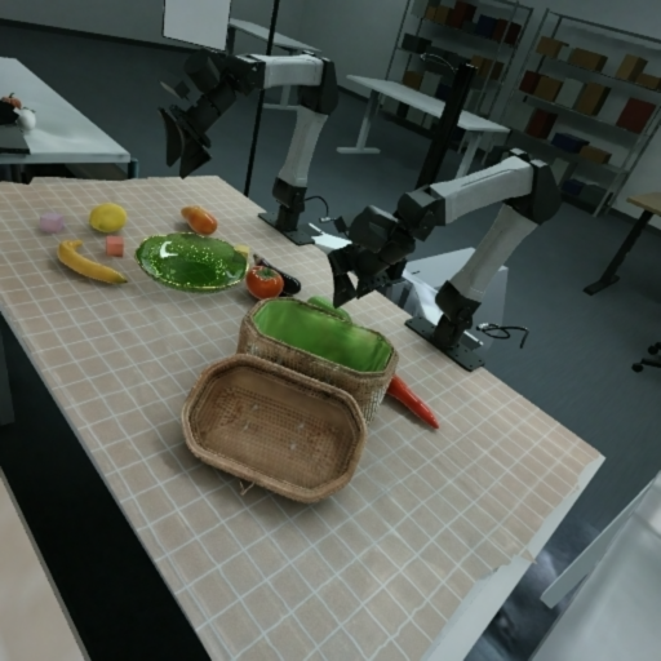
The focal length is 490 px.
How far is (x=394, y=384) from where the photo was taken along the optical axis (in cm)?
91.9

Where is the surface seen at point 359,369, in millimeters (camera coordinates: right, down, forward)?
(54, 73, 912)

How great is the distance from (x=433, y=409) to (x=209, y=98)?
785 mm

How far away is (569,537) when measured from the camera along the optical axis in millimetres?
1749

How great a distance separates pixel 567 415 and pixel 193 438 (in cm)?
214.5

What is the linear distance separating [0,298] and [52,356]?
0.633ft

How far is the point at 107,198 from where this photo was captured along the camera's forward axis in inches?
52.15

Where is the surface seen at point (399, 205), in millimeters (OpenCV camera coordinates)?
(127, -229, 901)

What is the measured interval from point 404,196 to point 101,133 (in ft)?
4.557

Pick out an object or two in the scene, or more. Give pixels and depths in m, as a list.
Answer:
- yellow banana (103,275): 0.991 m
- green plate (187,271): 1.114 m
- brown wicker basket (280,367): 0.762 m
- orange mango (202,225): 1.246 m

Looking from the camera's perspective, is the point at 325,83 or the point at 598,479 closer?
the point at 325,83

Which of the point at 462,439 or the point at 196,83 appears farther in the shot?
the point at 196,83

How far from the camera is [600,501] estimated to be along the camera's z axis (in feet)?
6.353

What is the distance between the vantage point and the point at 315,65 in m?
1.155

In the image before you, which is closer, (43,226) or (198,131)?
(198,131)

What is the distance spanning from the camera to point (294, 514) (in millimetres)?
682

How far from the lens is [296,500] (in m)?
0.687

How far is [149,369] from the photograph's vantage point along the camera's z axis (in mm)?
839
